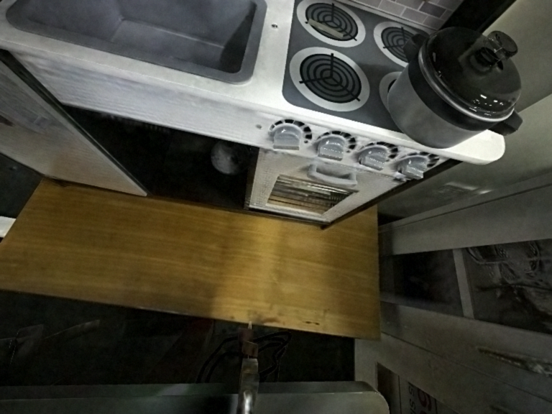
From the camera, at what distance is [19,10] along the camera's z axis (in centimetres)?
20.2

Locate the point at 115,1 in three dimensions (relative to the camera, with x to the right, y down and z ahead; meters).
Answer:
(-0.248, -0.318, 0.300)

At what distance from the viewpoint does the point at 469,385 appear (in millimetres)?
502

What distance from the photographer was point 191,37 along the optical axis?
0.336 m

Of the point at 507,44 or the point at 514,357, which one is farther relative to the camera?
the point at 514,357

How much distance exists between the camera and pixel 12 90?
0.253 meters

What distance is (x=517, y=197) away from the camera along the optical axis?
483 millimetres

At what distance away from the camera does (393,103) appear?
9.89 inches

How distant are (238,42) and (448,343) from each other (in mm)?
917

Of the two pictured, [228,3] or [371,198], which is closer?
[228,3]

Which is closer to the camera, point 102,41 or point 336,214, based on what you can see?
point 102,41

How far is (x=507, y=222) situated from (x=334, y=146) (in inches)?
21.76

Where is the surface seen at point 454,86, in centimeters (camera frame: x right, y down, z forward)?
(18.0, -12.1, 19.6)

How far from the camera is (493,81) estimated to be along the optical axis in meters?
0.198

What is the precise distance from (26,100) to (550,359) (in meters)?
1.003

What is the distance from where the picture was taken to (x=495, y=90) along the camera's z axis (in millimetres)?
195

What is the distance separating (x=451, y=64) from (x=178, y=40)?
15.37 inches
